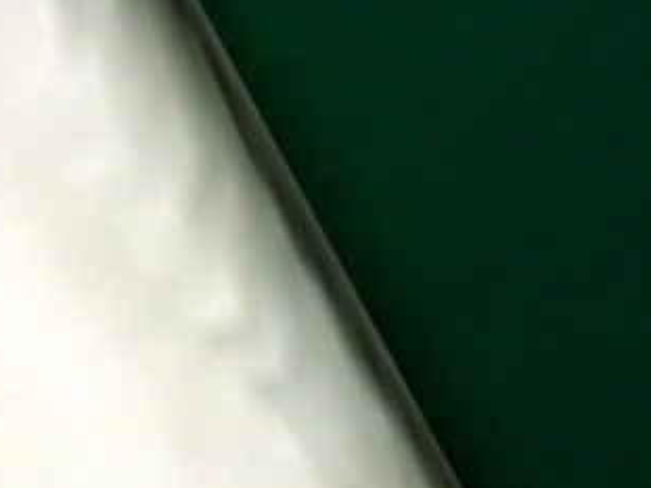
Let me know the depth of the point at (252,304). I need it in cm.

42.4 cm

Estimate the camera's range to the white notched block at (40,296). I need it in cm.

42.5 cm

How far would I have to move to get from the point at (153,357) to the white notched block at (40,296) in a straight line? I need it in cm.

1.7 cm

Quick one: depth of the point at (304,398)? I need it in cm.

42.2 cm

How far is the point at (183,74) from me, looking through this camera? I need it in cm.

43.1 cm

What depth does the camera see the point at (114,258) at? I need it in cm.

42.6 cm

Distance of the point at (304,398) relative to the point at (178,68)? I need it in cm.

4.8 cm

